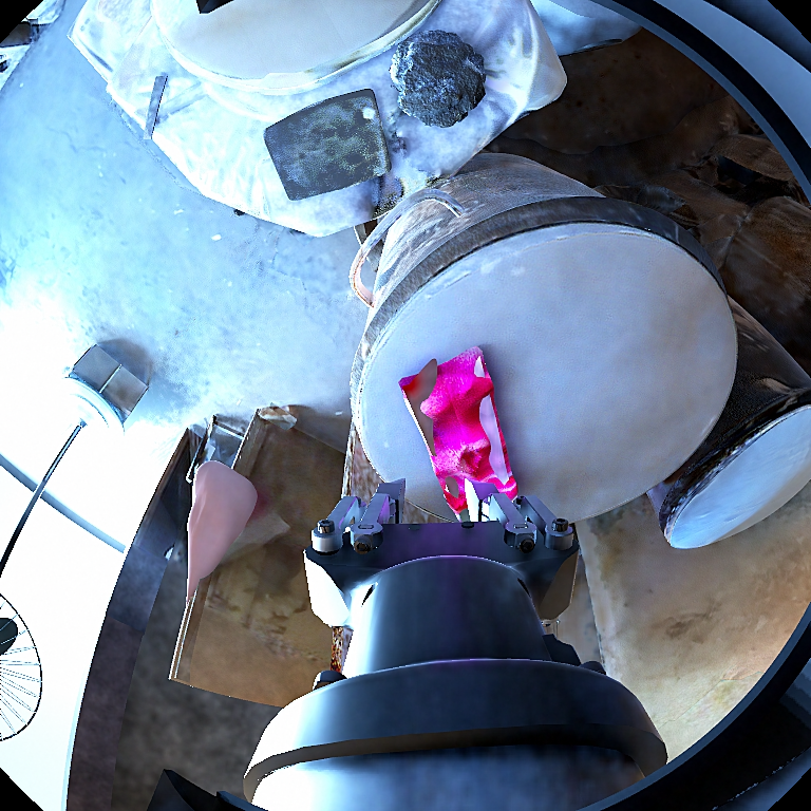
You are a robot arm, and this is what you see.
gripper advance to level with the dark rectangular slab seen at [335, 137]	17.0 cm
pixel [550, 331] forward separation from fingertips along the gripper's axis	3.6 cm
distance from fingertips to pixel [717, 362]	28.3 cm
